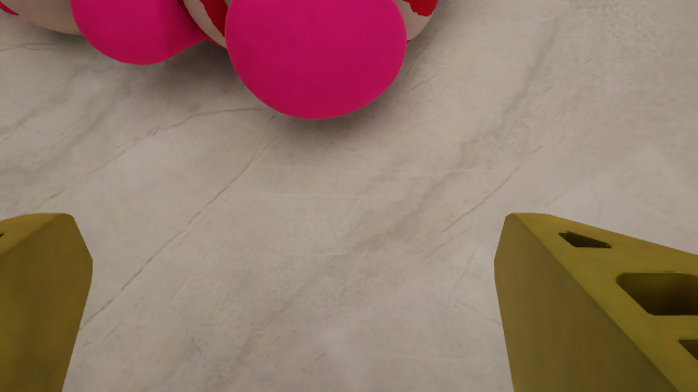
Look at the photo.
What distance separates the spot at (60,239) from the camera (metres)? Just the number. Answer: 0.080
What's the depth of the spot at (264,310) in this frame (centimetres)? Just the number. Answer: 16.3
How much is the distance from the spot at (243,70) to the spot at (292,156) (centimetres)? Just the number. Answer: 4.4
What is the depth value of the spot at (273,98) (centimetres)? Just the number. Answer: 15.2
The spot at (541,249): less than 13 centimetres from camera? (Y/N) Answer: Y
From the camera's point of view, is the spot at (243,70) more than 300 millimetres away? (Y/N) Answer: N
